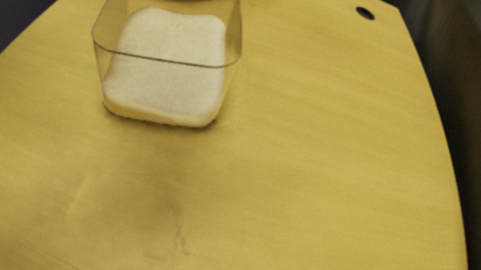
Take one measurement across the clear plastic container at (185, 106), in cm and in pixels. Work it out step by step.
Physical span ≈ 17.3 cm
Edges: (91, 33), (239, 58)
Span in pixels = √((239 − 91)² + (58 − 33)²) = 150 px
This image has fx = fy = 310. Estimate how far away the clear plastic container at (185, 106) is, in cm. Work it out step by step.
Depth = focal length × physical span ÷ span in pixels = 310 × 17.3 ÷ 150 = 35.8 cm
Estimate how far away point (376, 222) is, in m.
0.344
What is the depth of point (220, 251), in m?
0.294
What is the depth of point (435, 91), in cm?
61.9
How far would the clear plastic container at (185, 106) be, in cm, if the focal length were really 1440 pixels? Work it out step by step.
Depth = focal length × physical span ÷ span in pixels = 1440 × 17.3 ÷ 150 = 166.1 cm
